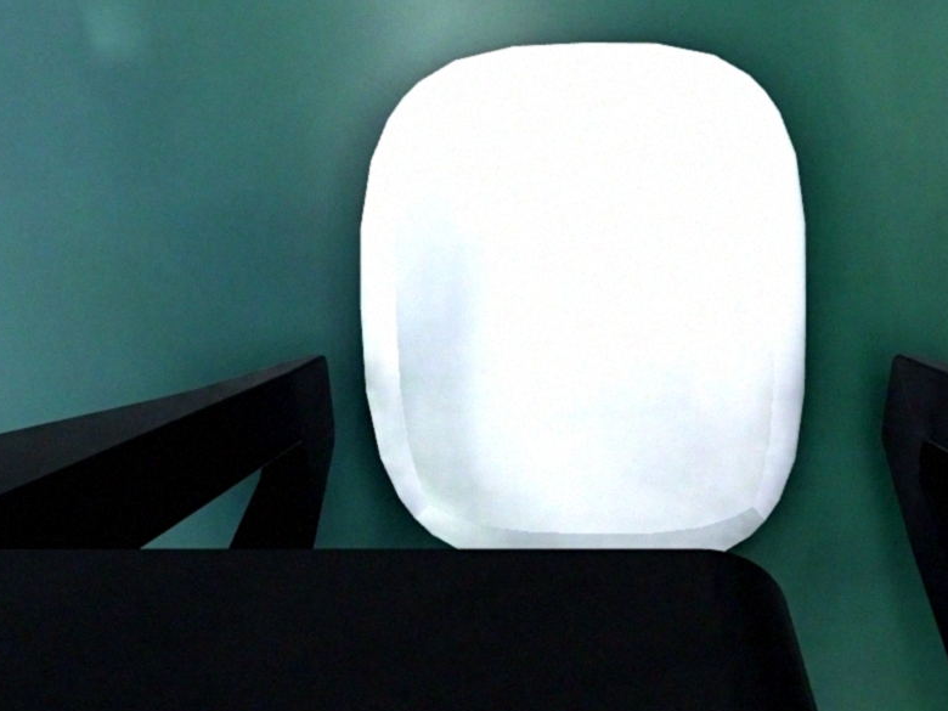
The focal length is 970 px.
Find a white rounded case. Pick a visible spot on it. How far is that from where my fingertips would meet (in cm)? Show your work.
Where the fingertips would meet: pixel (608, 394), depth ≈ 14.2 cm
White rounded case: pixel (630, 357), depth ≈ 13.8 cm
Ahead = object depth - fingertip depth = 13.8 - 14.2 = -0.4 cm
Right of the fingertips ≈ 0.3 cm
Down from the fingertips ≈ -0.6 cm
Straight-line distance = sqrt(ahead^2 + right^2 + down^2) = sqrt((-0.4)^2 + 0.3^2 + (-0.6)^2) = 0.8 cm
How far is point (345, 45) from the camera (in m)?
0.157
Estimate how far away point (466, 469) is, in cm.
14.1
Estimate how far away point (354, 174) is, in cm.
15.9
